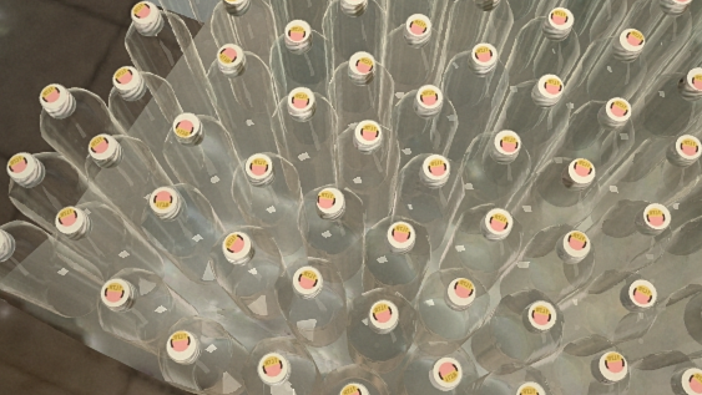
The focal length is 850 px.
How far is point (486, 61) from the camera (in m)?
0.854
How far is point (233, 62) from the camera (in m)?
0.845
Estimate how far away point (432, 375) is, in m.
0.749
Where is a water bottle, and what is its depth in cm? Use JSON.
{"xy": [196, 359], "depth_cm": 76.5}
